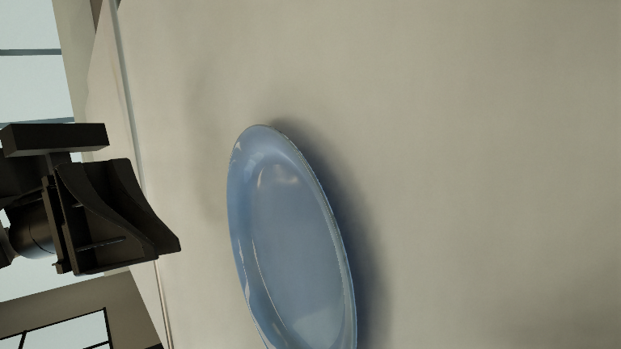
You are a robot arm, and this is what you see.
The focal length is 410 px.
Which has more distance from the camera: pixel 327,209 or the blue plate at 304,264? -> The blue plate at 304,264.
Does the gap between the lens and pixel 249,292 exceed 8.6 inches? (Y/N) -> Y.
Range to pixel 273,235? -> Approximately 11.4 inches.
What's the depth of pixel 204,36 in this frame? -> Approximately 14.2 inches.
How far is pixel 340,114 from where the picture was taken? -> Approximately 7.8 inches.
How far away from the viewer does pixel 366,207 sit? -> Approximately 7.6 inches.
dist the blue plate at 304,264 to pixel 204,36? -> Approximately 8.9 inches.
